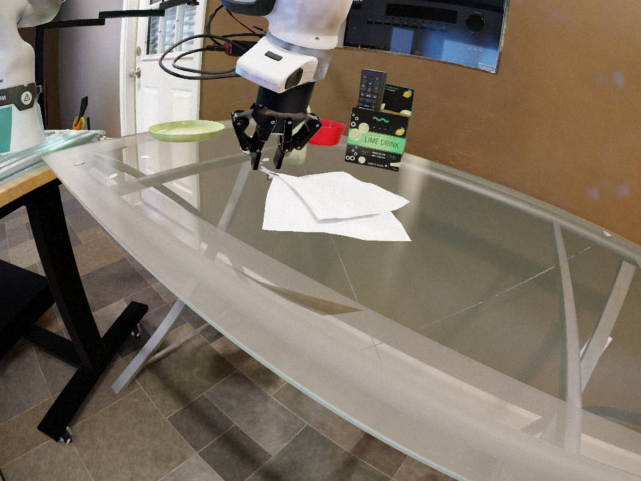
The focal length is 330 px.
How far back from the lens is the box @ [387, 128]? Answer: Approx. 23.7in
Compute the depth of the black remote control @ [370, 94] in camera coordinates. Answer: Approx. 23.2in
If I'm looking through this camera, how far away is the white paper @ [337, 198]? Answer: Approx. 17.1in
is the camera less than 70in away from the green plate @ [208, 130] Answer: Yes
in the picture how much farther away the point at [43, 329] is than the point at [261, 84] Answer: Approx. 22.2in
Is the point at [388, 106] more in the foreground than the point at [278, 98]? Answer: No
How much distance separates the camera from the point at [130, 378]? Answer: Approx. 34.9in
